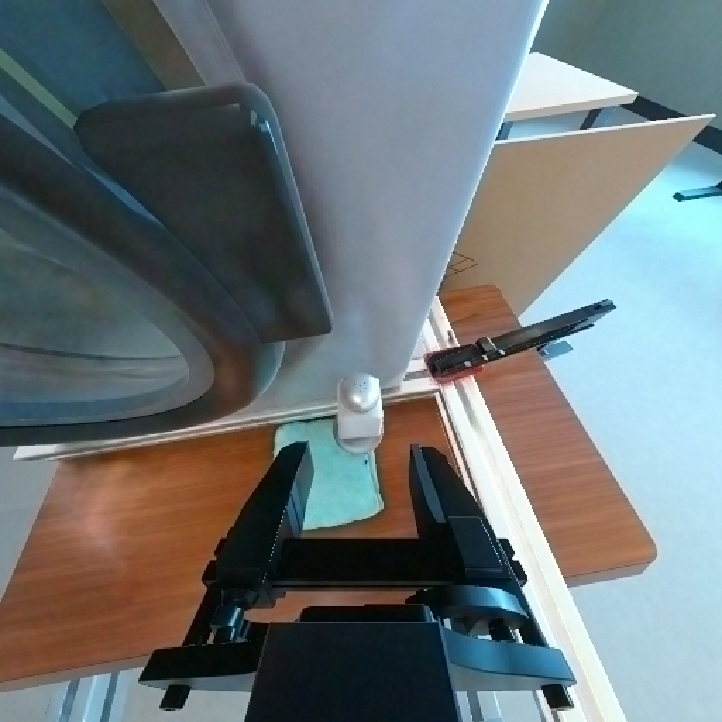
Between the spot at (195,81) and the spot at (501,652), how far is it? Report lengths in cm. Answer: My estimate is 26 centimeters.
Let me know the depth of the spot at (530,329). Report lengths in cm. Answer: 21 centimeters.
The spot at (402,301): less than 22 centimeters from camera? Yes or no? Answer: yes
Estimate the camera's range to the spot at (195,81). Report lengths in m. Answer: Somewhere near 0.11 meters.
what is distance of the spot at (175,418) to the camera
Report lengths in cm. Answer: I'd say 14 centimeters.
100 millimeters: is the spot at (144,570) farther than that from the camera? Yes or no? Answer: yes
